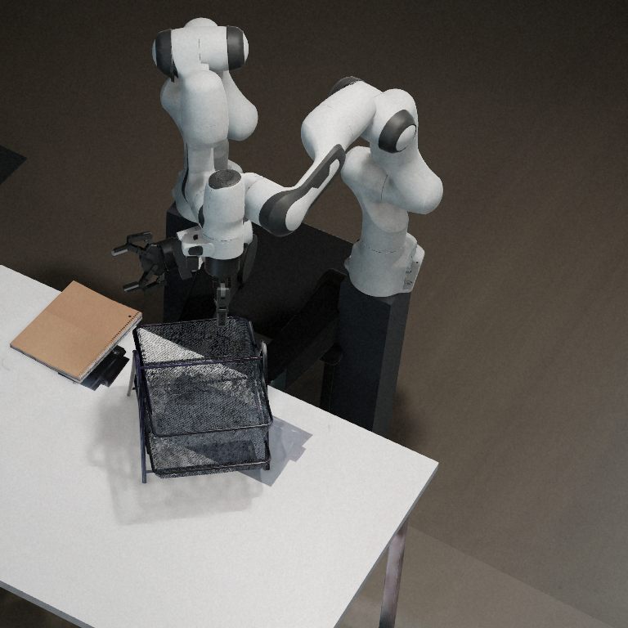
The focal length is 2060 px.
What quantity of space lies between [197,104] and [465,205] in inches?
71.71

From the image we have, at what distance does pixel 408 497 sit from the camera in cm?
460.5

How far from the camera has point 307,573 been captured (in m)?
4.443

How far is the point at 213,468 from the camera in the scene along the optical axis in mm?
4509

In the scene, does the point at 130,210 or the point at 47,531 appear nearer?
the point at 47,531

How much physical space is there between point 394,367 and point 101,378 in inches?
37.54

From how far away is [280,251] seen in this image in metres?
5.513

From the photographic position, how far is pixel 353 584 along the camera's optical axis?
4433 millimetres

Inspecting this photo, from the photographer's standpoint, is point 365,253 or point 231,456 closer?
point 231,456

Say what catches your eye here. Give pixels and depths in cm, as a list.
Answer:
- spiral notebook (63, 336): 484.2 cm
- black mesh file tray (140, 376): 447.7 cm

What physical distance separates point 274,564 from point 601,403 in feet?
5.484

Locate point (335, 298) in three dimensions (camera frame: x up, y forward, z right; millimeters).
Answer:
(41, 5230, 55)

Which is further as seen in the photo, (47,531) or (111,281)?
(111,281)

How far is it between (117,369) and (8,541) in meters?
0.548

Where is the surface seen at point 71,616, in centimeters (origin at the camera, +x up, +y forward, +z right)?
(-63.6, 432.5, -50.9)

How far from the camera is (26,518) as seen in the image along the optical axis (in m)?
4.486

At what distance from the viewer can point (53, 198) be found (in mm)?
6228

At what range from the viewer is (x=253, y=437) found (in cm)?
447.7
